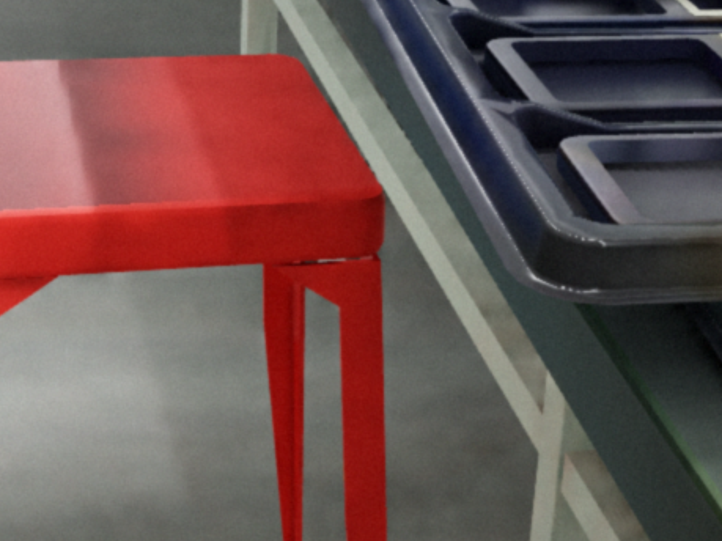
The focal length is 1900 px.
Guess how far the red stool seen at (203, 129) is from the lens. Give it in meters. About 1.27 m
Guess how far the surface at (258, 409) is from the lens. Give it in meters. About 2.12 m
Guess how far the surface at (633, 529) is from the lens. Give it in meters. About 1.36 m
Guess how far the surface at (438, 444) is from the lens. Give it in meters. About 2.07 m
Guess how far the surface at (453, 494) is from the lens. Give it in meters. About 1.98 m
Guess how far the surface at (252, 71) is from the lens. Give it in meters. About 1.37 m
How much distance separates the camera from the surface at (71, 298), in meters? About 2.34 m
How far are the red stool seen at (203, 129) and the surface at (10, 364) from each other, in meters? About 0.98 m
